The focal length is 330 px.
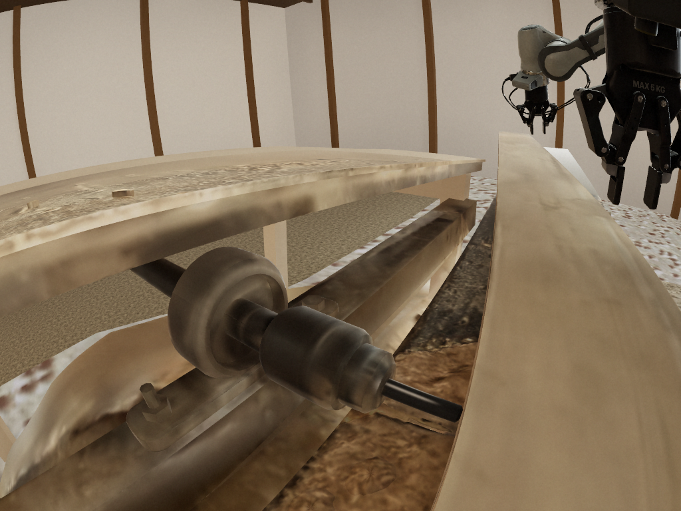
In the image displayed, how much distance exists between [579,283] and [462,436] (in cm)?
15.8

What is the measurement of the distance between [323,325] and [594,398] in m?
0.148

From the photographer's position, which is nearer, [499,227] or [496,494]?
[496,494]

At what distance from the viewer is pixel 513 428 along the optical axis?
0.349 feet

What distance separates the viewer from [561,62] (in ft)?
1.899

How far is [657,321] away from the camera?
0.460 feet

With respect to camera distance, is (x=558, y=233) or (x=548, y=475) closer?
(x=548, y=475)

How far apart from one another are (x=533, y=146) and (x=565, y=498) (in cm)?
110.3

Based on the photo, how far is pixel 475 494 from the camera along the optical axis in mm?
85

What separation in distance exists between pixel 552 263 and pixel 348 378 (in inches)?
7.15

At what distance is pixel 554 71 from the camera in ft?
1.994

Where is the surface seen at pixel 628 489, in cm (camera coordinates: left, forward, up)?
(-10.6, 6.5, -8.6)

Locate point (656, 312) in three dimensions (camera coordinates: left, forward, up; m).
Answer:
(-0.214, 0.148, -0.039)

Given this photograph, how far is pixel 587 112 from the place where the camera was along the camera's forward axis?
7.81 inches

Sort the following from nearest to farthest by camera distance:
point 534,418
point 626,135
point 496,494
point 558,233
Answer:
point 496,494
point 534,418
point 626,135
point 558,233

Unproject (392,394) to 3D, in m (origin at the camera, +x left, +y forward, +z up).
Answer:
(-0.028, 0.167, -0.075)

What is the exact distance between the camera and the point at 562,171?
549 millimetres

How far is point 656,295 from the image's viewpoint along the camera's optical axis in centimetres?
16.4

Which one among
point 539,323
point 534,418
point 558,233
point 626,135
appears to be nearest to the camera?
point 534,418

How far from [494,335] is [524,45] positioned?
91.1 cm

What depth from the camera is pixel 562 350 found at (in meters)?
0.140

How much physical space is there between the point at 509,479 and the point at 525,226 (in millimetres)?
265

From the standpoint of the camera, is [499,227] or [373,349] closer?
[373,349]
